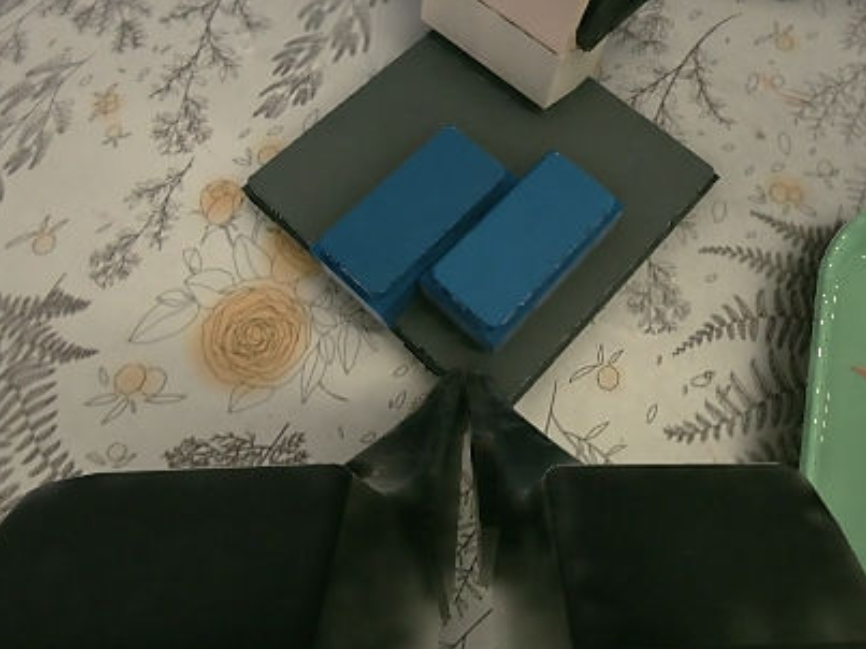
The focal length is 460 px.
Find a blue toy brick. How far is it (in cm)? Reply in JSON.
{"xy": [381, 263], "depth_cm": 13.9}
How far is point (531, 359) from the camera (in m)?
0.151
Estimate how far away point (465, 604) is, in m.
0.144
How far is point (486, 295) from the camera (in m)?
0.137
